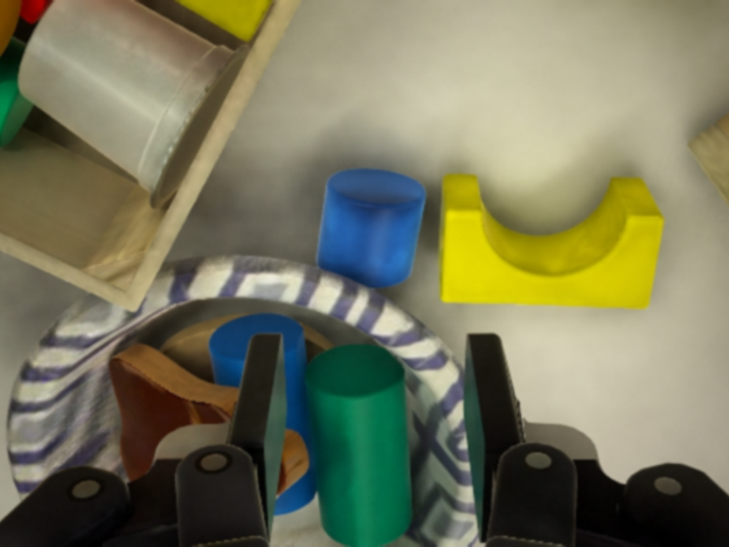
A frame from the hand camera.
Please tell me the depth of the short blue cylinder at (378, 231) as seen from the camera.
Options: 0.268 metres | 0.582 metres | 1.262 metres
0.268 metres

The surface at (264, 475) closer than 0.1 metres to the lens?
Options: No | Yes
No

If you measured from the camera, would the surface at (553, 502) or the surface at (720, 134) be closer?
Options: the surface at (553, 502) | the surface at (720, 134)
the surface at (553, 502)

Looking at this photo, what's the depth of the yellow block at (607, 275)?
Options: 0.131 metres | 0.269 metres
0.269 metres

